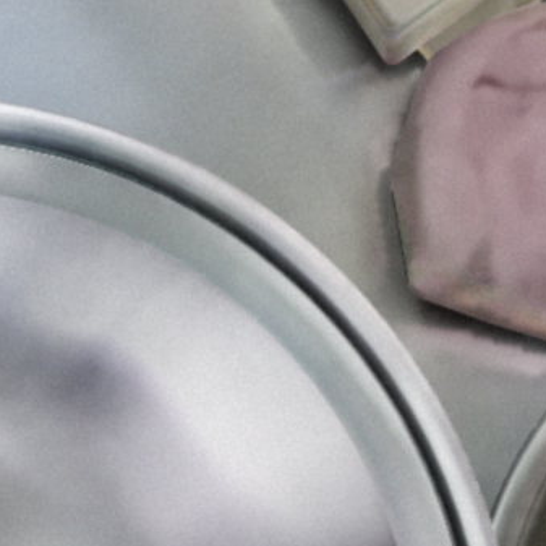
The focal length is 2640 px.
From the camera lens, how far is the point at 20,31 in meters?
0.92

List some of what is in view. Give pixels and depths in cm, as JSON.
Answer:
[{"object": "large steel bowl", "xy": [316, 266], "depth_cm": 77.5}]

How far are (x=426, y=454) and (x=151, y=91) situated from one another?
212 mm

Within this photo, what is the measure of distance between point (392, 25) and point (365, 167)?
0.05m

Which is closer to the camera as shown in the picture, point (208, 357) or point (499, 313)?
point (208, 357)

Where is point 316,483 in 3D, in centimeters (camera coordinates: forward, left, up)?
(75.0, -1.2, -5.9)

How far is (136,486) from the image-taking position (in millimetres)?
732

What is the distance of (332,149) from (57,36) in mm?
105

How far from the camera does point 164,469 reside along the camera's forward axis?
737 mm

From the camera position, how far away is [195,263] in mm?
776

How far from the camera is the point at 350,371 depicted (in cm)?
76.4

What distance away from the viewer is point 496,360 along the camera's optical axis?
886 millimetres

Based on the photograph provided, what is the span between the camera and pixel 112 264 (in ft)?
2.54

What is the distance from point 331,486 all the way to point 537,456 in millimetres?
74

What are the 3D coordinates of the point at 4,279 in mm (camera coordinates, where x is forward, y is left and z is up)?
(767, 78, -2)

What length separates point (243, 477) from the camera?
29.28 inches
